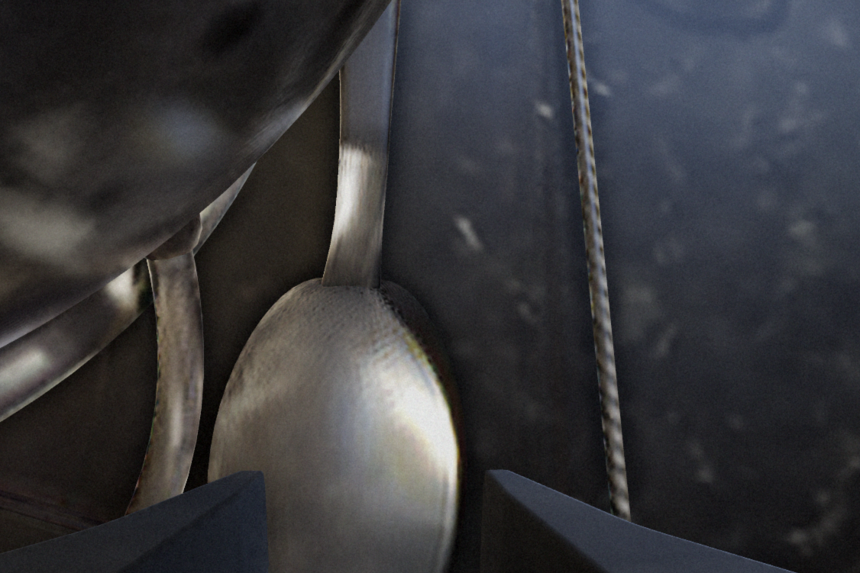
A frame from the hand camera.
Gripper needs to face the thin twisted-wire utensil. What's the shift across and up/down? Round it. Spell it out.
Right by three centimetres, up by two centimetres

Should the hand be moved left or right to match up with the spot at pixel [67, 336]?
Left

From the gripper's perspective, how far above or below its aim is the spot at pixel [67, 336]? Round it. Spell it out.
Up by one centimetre

How far to go forward till I'm level with the thin twisted-wire utensil? Round it. Spell it out.
Four centimetres

